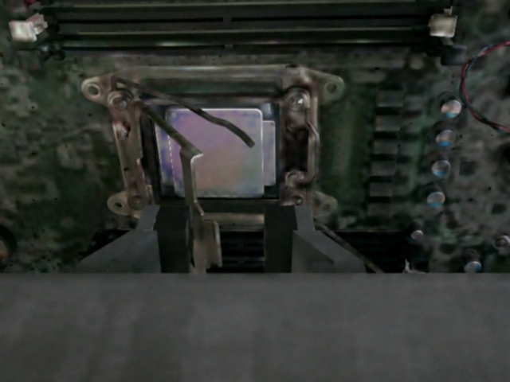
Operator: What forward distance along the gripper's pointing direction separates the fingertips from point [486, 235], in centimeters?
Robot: 5.7 centimeters.
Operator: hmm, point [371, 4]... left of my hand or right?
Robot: Right.
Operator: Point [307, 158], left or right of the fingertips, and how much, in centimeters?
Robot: 3.1 centimeters to the right.
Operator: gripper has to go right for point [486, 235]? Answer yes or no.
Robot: Yes.
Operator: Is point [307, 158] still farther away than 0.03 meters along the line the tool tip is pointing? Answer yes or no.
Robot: Yes.
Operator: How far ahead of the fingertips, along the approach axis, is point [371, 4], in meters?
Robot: 0.051 meters.
